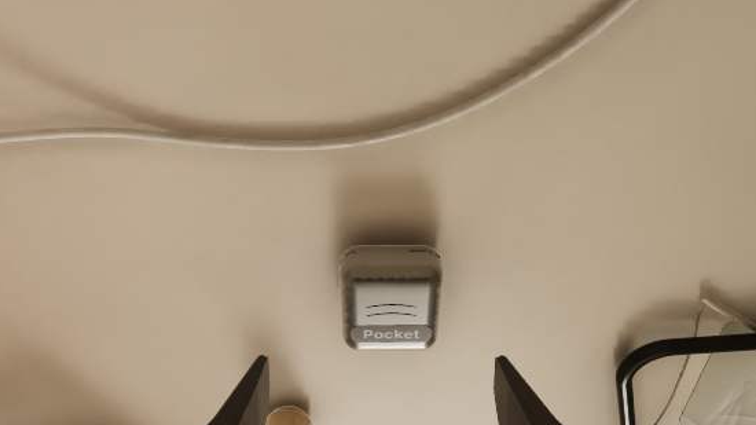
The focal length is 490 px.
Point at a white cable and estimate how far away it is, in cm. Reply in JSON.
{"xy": [579, 41], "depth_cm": 15.2}
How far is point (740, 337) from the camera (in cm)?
21.3
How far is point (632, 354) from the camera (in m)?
0.220
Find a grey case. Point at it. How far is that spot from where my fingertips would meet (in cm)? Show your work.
Where the fingertips would meet: pixel (381, 373), depth ≈ 14.2 cm
Grey case: pixel (386, 310), depth ≈ 18.7 cm
Ahead = object depth − fingertip depth = 18.7 − 14.2 = 4.5 cm
Right of the fingertips ≈ 0.3 cm
Down from the fingertips ≈ -0.5 cm
Total distance = √(ahead² + right² + down²) = √(4.5² + 0.3² + (-0.5)²) = 4.5 cm
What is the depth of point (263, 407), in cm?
13.3
